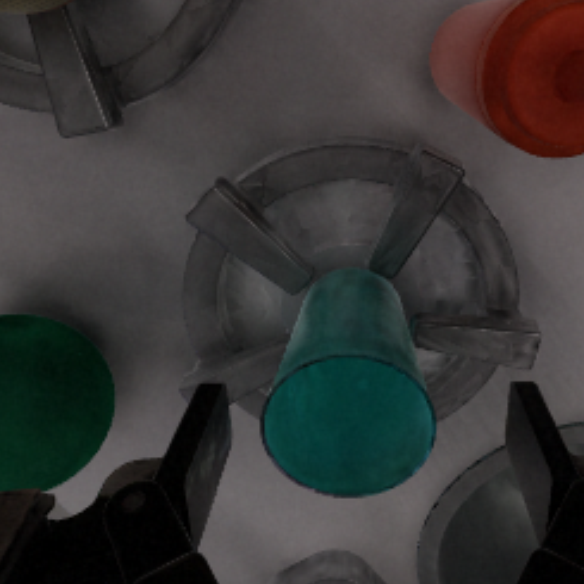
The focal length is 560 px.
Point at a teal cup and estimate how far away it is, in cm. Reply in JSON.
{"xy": [370, 394], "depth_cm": 20.0}
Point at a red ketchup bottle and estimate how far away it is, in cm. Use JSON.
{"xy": [458, 60], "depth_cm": 14.0}
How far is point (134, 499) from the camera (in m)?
0.111
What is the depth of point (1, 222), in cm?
21.5
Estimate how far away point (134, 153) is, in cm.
20.7
